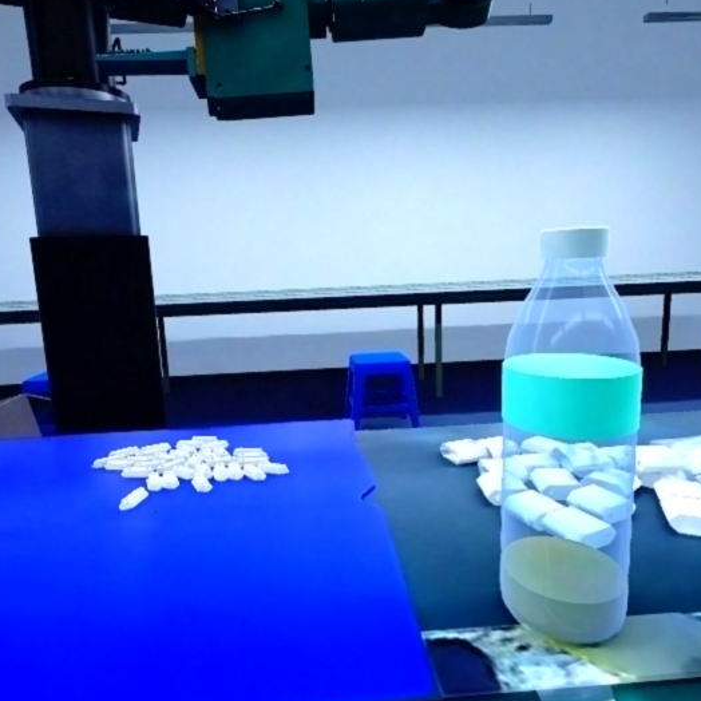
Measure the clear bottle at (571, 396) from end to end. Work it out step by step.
True size ≈ 18.2 cm
Endpoints: (569, 642), (573, 258)
Apparent size = sqrt((573 - 569)^2 + (642 - 258)^2) = 384 px
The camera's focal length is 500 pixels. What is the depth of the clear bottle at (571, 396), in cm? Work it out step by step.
Distance = focal length * true size / apparent size = 500 * 18.2 / 384 = 23.7 cm
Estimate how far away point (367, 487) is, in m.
0.427
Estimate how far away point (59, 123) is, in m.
0.619
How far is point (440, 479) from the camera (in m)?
0.446
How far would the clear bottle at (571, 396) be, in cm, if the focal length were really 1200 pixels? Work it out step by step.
Distance = focal length * true size / apparent size = 1200 * 18.2 / 384 = 56.9 cm
